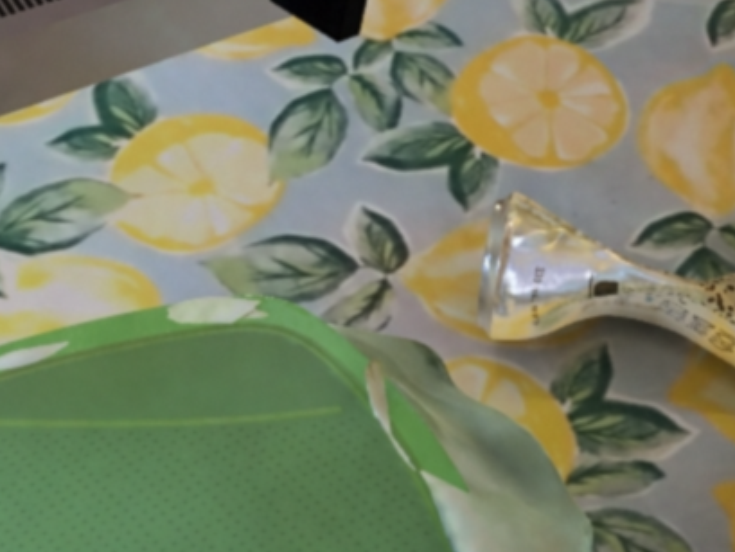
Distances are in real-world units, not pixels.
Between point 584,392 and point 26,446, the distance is thirty-three centimetres.
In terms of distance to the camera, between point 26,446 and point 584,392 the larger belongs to point 584,392.
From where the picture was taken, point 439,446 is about fifty-three centimetres away.
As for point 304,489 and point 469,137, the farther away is point 469,137.
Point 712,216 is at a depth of eighty-six centimetres.
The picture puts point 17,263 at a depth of eighty-five centimetres.
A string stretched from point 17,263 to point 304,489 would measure thirty-seven centimetres.
